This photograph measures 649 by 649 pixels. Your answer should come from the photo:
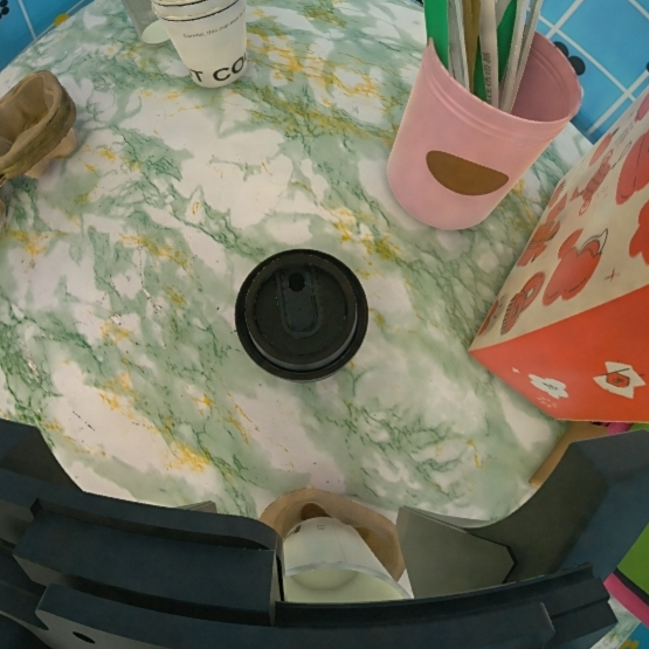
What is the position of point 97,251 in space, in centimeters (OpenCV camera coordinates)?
(-20.8, -6.3, 32.0)

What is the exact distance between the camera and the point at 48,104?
287 millimetres

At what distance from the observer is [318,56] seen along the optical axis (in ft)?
1.183

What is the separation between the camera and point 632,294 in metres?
0.126

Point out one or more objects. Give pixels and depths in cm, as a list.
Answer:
- white wrapped straw (508, 87): 22.2 cm
- cup carrier (11, 133): 30.2 cm
- black cup lid (284, 320): 24.8 cm

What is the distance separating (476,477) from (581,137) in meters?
0.383

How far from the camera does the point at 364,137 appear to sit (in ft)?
1.125

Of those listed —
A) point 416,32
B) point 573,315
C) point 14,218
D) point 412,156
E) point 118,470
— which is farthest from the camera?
point 416,32

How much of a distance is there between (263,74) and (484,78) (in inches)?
9.33

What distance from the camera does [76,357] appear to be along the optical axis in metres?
0.304

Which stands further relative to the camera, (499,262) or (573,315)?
(499,262)

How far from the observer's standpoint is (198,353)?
1.009ft

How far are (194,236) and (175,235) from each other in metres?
0.018

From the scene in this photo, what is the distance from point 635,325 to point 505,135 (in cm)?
12.5

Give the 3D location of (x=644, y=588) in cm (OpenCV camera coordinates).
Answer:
(26.8, 23.1, 20.8)

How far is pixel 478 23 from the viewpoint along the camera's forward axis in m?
0.190

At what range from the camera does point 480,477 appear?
0.969 feet

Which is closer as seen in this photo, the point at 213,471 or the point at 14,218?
the point at 213,471
